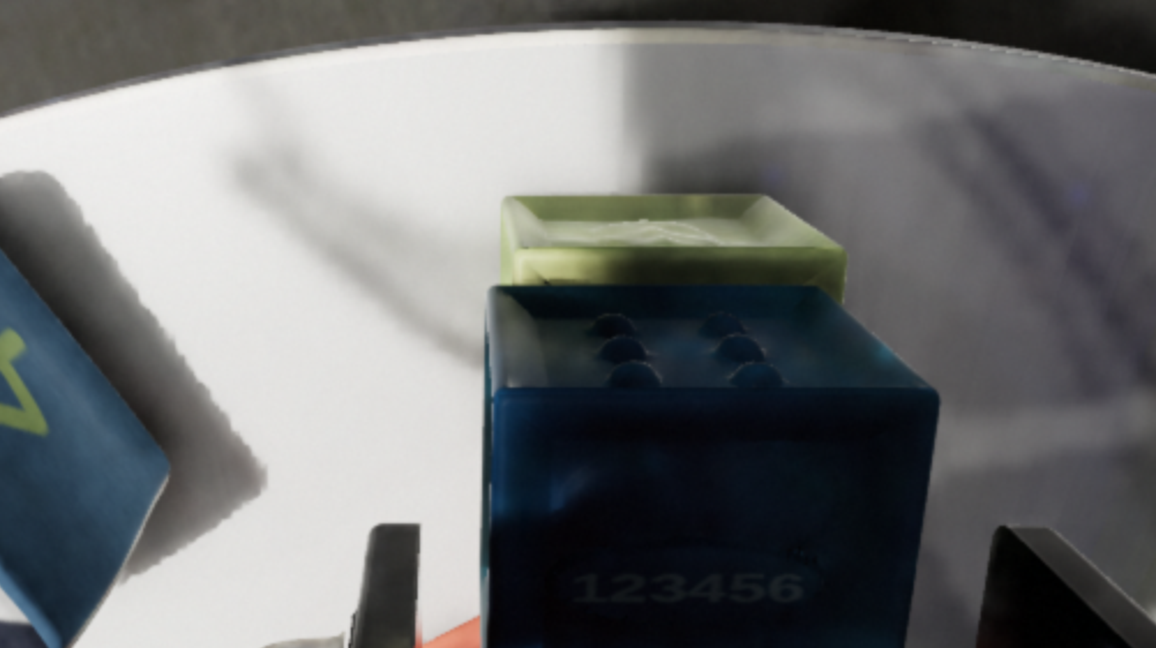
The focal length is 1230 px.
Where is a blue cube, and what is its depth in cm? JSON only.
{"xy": [621, 552], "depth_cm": 15.5}
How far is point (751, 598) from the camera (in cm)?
15.7
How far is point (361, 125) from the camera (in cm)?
24.2
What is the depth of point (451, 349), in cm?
25.6
